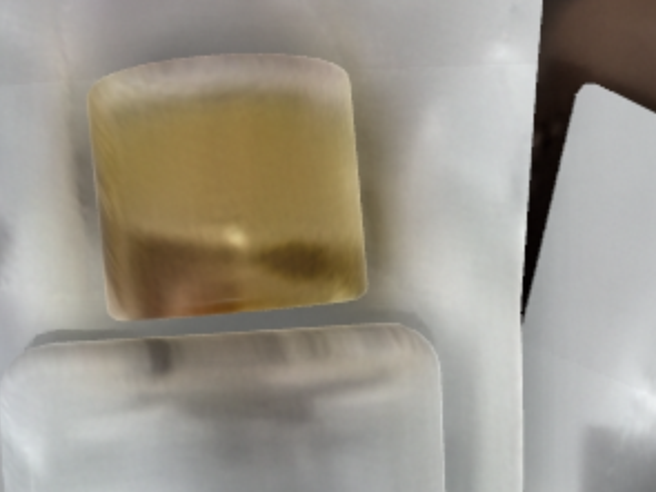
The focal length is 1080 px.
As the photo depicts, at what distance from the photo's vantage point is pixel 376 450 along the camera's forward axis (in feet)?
0.342

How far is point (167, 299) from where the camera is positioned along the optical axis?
3.94 inches

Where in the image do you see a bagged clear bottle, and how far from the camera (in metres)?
(236,308), 0.099 metres

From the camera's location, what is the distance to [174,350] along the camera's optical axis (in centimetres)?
10.6

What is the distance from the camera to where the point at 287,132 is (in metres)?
0.101

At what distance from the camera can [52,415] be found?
4.08 inches

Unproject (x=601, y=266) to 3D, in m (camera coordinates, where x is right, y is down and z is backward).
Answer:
(0.030, 0.002, -0.119)

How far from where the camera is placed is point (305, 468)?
0.341 feet

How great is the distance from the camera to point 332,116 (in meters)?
0.105

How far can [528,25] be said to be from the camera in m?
0.120
